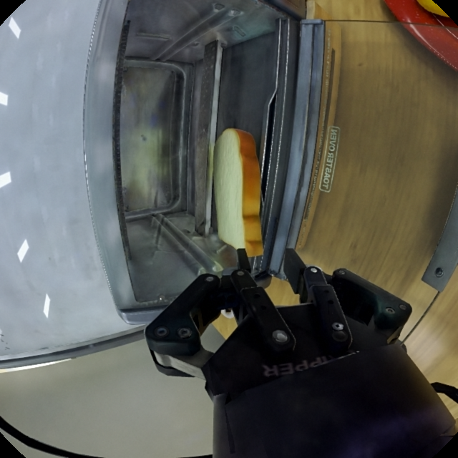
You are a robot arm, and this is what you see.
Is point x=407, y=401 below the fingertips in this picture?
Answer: Yes.
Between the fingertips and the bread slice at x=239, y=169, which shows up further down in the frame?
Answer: In the frame, the fingertips appear further down.
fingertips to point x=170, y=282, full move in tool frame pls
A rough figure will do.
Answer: The fingertips will meet point x=170, y=282 after a gripper-frame move of 9 cm to the left, 4 cm down and 3 cm forward.
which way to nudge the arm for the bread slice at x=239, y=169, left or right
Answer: To grasp the bread slice at x=239, y=169, the jaws have to slide left.
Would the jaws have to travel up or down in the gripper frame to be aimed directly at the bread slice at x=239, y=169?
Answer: To aim directly at the bread slice at x=239, y=169, the end effector must shift, in its own frame, up.
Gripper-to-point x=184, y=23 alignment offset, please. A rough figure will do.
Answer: The lateral and vertical move bringing the gripper in line with point x=184, y=23 is 8 cm to the left and 24 cm up.
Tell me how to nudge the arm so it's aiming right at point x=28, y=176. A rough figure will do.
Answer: In the wrist camera view, aligning the jaws with point x=28, y=176 takes a move of 40 cm to the left and 9 cm up.
